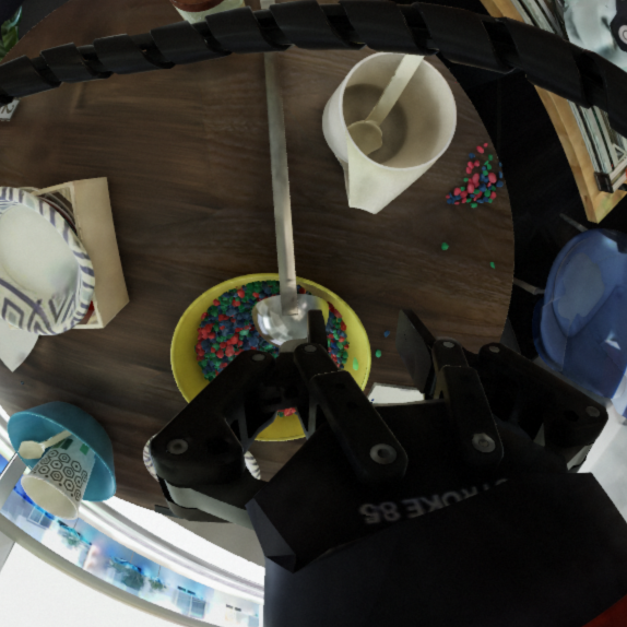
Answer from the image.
Between the surface at column 243, row 219 and the chair seen at column 625, row 352, which is further from where the shot was taken? Answer in a sentence. Answer: The chair seen at column 625, row 352 lies farther out.
Between the yellow bowl seen at column 186, row 374 and the silver ladle seen at column 286, row 311, which is further from where the shot was taken? Answer in a sentence. Answer: The yellow bowl lies farther out.
Between the surface at column 357, row 417 and the patterned bowl seen at column 36, row 297, which is further from where the shot was taken? Answer in a sentence. Answer: The patterned bowl seen at column 36, row 297 lies farther out.
Between the surface at column 436, row 418 and the surface at column 235, row 196, which is further from where the shot was taken? Answer in a sentence. Answer: The surface at column 235, row 196 lies farther out.
